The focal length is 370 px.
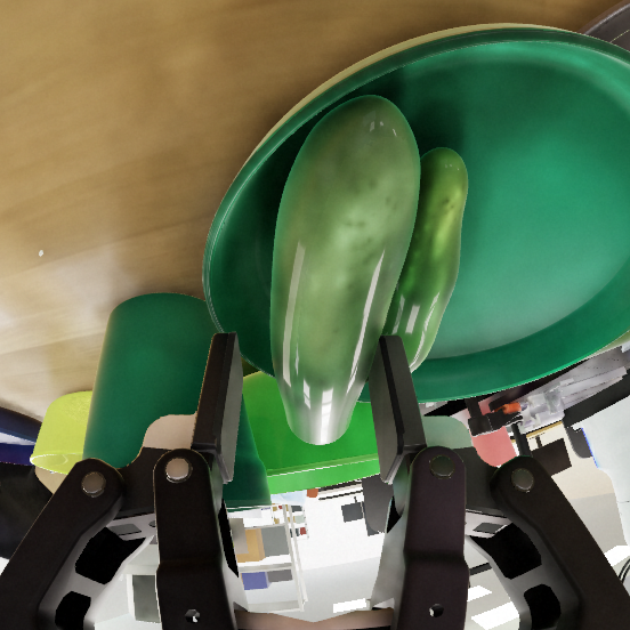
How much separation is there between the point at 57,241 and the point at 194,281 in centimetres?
5.5

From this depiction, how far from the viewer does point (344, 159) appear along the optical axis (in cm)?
6.2

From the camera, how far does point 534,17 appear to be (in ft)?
0.213

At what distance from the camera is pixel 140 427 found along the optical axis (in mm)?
104

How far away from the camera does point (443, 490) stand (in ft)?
0.216

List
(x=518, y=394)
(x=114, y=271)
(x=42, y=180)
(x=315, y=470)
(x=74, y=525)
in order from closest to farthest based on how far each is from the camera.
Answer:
(x=74, y=525) → (x=42, y=180) → (x=114, y=271) → (x=315, y=470) → (x=518, y=394)

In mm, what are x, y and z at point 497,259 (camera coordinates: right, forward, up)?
(67, 125, 20)

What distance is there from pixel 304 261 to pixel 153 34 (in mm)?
62

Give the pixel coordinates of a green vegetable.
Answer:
(357, 194)

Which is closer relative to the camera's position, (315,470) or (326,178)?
(326,178)

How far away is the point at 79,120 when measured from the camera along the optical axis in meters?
0.071

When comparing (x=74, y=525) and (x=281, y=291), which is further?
(x=281, y=291)

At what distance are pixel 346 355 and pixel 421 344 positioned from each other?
0.041 metres

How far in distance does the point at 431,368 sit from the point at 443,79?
15.6 centimetres

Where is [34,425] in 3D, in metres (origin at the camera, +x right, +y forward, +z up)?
(-0.225, 0.234, -0.091)

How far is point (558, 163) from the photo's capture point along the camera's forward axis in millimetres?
87

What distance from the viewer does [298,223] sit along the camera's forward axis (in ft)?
0.244

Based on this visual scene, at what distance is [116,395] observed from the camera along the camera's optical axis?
111 millimetres
